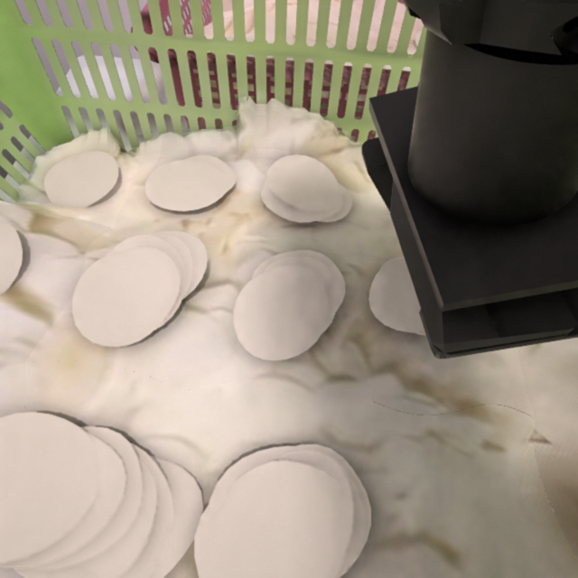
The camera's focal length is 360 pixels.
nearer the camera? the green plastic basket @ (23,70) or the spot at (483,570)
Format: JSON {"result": "spot at (483,570)"}
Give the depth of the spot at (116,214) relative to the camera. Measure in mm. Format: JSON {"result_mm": 269}
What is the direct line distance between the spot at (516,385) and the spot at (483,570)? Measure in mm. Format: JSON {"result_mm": 95}
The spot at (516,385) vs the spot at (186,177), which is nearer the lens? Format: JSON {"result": "spot at (516,385)"}
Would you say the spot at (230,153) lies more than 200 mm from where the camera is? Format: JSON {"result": true}
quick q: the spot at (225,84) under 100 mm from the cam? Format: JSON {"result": false}
